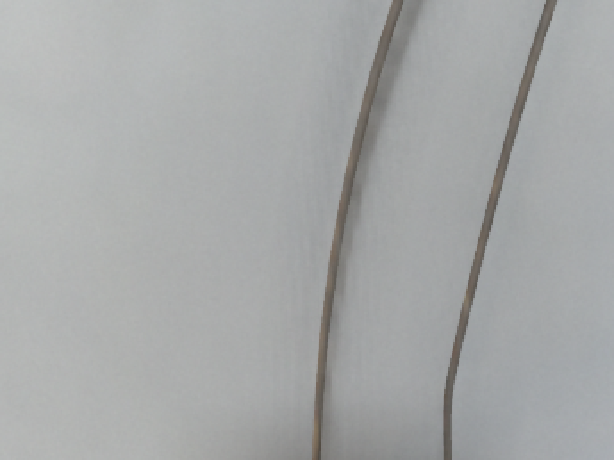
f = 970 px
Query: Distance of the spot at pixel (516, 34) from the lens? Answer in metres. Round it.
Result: Approximately 0.09m
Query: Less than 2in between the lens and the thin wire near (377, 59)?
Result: No
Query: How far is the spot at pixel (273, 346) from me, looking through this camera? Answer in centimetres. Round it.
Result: Approximately 11cm
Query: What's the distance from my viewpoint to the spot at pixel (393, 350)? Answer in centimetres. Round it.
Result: Approximately 11cm
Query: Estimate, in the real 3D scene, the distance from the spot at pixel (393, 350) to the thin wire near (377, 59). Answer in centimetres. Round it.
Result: Approximately 4cm
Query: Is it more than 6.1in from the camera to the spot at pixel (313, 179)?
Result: No
